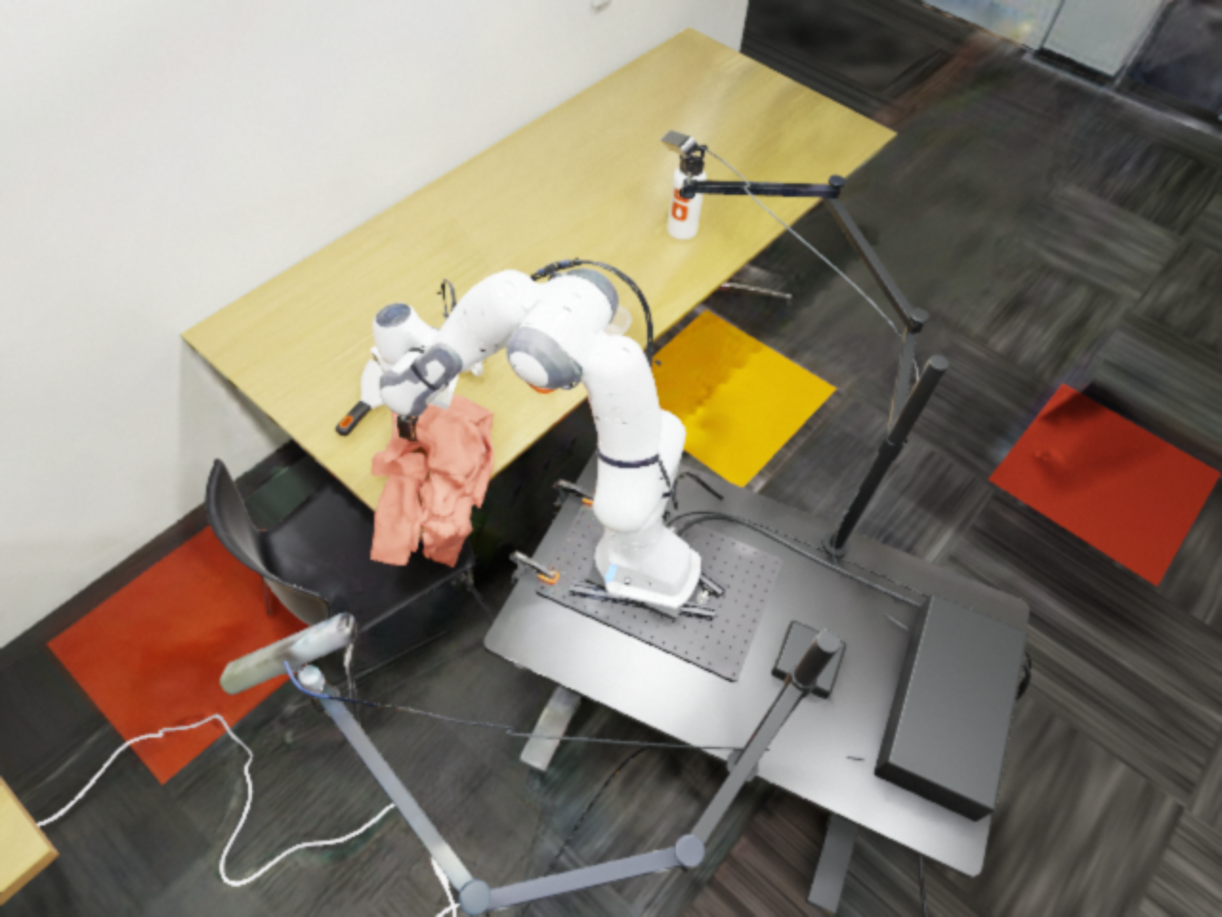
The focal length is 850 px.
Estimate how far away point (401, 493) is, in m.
1.925
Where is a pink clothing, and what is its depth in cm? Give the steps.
Position in the image: (398, 514)
Endpoints: (387, 479), (488, 482)
Size in pixels = sqrt((488 - 387)**2 + (482 - 479)**2) = 101 px
Real size ~ 23.5 cm
Depth = focal length * real size / size in pixels = 850 * 23.5 / 101 = 197.8 cm
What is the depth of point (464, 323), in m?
1.368
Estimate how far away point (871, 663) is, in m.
1.737
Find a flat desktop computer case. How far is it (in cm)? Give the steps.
Position in the image: (970, 686)
Endpoints: (931, 802), (982, 613)
Size in pixels = sqrt((982 - 931)**2 + (802 - 613)**2) = 196 px
Real size ~ 38.8 cm
Depth = focal length * real size / size in pixels = 850 * 38.8 / 196 = 168.3 cm
